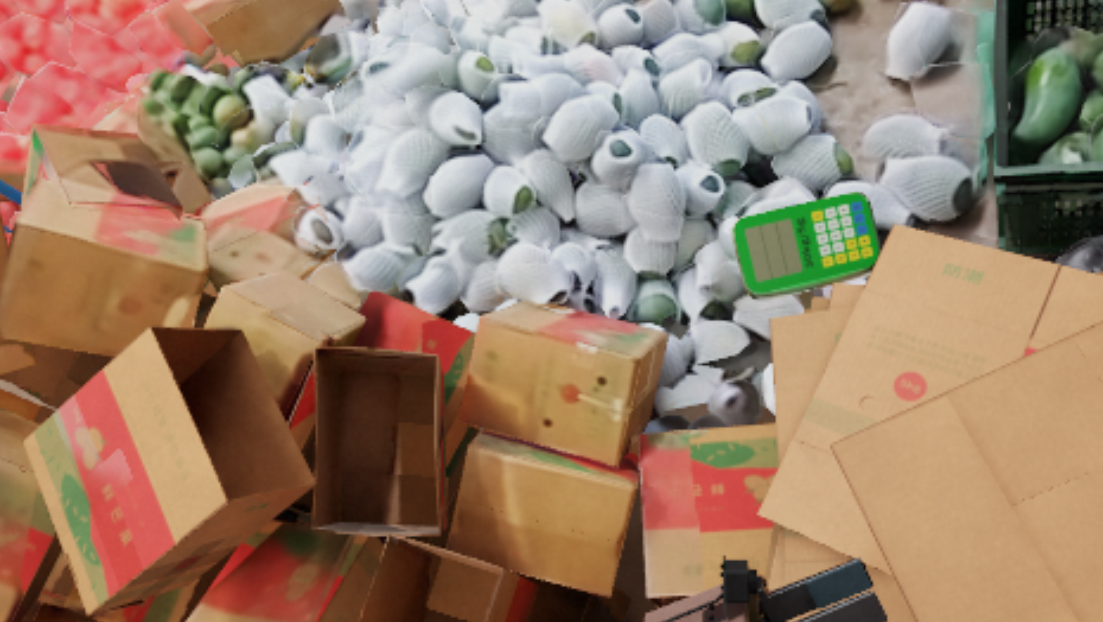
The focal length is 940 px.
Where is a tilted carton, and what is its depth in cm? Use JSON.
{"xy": [195, 487], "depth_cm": 130.0}
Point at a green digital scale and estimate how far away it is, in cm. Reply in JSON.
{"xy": [774, 252], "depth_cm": 165.8}
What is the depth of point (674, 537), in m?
1.61
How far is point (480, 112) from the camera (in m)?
2.07
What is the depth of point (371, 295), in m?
2.00
